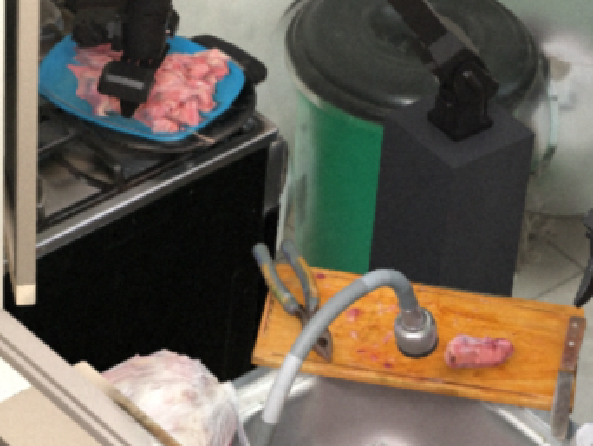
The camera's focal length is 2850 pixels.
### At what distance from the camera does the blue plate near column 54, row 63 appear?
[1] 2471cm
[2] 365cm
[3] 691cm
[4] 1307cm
2

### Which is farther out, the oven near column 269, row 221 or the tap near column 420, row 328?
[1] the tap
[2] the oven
2

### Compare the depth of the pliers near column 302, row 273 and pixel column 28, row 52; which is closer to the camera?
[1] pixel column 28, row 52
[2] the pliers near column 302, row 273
1

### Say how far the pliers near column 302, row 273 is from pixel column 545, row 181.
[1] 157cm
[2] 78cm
1

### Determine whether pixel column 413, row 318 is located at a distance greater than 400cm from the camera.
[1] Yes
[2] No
2

